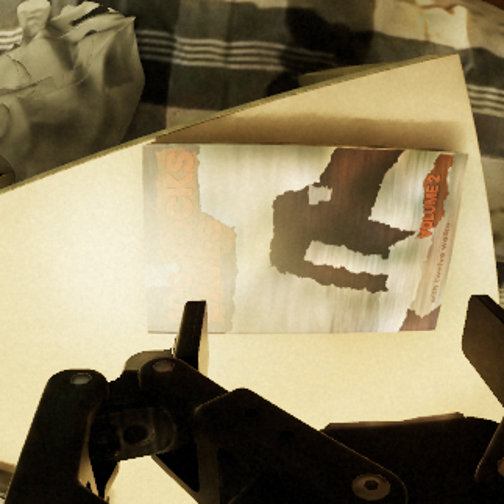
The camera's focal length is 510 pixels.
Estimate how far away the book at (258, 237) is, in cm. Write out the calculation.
True size ≈ 16.9 cm
Endpoints: (143, 237), (455, 237)
Size in the image = 455 - 143 = 312 px
Distance from the camera = focal length · true size / size in the image = 510 · 16.9 / 312 = 27.6 cm
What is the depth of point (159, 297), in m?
0.273
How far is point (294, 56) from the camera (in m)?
0.657
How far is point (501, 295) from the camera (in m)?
0.750
